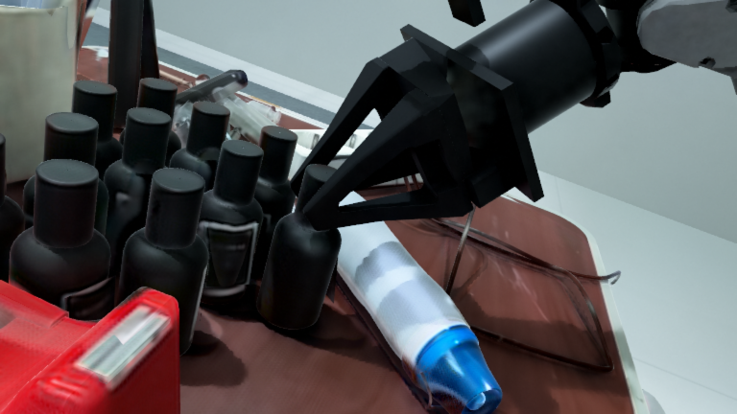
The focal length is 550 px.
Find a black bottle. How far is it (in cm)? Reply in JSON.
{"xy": [294, 249], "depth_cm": 27.0}
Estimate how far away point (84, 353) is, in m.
0.15
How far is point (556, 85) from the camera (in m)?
0.26
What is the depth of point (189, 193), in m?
0.22
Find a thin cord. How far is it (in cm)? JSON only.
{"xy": [535, 351], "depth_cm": 34.1}
